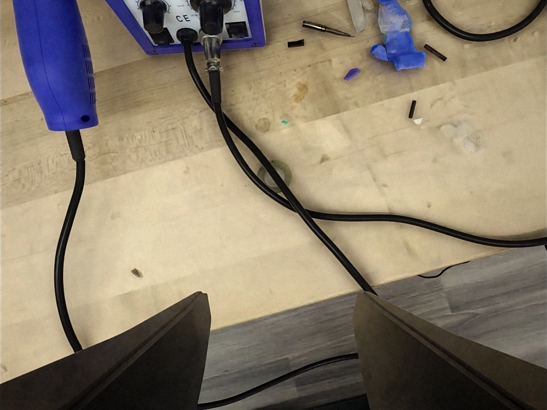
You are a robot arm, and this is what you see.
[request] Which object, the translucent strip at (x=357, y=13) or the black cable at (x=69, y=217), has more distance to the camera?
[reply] the translucent strip
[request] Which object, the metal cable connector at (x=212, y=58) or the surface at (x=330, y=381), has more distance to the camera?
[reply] the surface at (x=330, y=381)
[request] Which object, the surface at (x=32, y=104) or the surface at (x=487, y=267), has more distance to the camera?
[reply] the surface at (x=487, y=267)
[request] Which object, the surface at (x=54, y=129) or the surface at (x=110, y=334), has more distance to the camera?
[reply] the surface at (x=110, y=334)
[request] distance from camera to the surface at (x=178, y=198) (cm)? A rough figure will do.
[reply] approx. 32 centimetres
